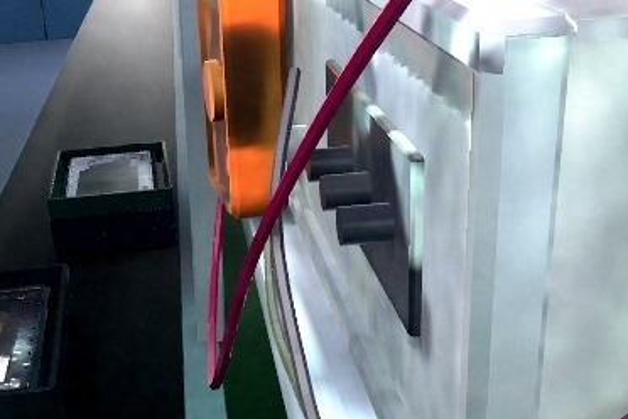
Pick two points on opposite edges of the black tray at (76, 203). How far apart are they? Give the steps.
Physical size ≈ 22.0 cm
Opposite edges: (49, 185), (170, 173)
Size in the image = sqrt((170 - 49)^2 + (185 - 173)^2) = 122 px
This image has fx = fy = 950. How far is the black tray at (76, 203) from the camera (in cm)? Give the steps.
Depth = focal length * physical size / size in the image = 950 * 22.0 / 122 = 171.3 cm
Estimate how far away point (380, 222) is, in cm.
32.8
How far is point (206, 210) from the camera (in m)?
1.291
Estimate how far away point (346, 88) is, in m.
0.260
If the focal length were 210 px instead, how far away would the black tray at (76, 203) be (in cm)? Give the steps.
Depth = focal length * physical size / size in the image = 210 * 22.0 / 122 = 37.9 cm
